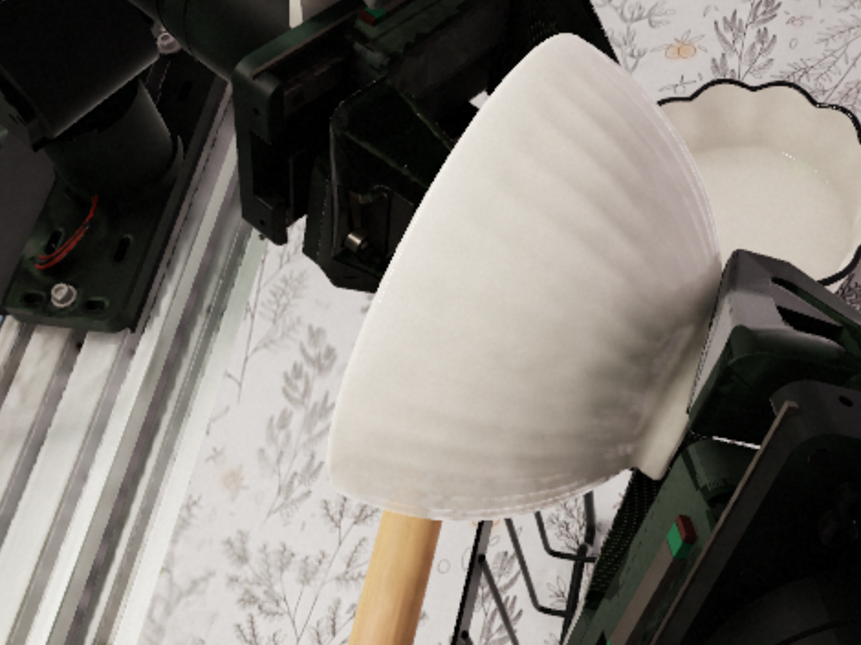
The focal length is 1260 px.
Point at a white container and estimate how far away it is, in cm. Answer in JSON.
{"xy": [570, 288], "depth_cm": 24.1}
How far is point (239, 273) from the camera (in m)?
0.706
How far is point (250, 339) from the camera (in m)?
0.660
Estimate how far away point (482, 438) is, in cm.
24.9
